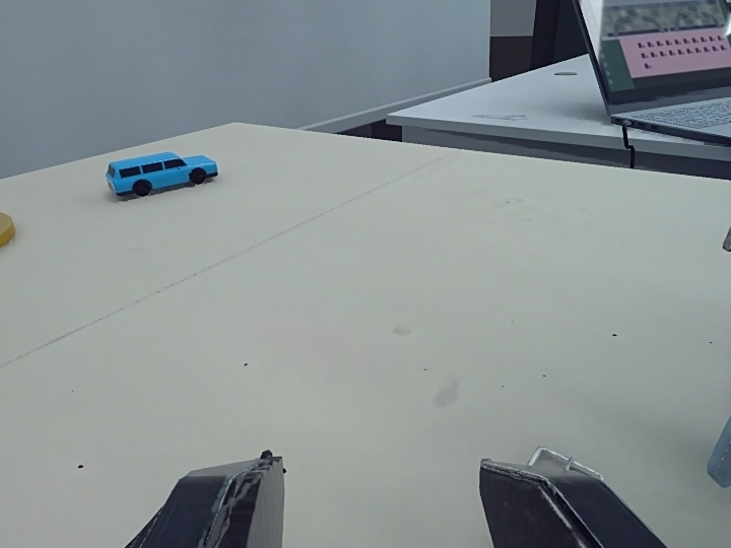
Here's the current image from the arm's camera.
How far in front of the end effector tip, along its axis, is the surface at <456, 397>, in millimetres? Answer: Around 127 millimetres to go.
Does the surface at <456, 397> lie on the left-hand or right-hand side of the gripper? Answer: Easy: right.
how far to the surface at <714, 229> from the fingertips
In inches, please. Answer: It's 14.8 inches.
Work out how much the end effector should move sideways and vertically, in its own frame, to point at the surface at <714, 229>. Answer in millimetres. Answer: Move the gripper 256 millimetres right and 34 millimetres up.
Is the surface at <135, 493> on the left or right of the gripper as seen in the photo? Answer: Left, I think.
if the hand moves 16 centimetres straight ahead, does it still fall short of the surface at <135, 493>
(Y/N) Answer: N
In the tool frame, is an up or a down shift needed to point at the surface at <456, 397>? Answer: In the end effector's frame, pointing straight at the surface at <456, 397> requires the gripper to move down.
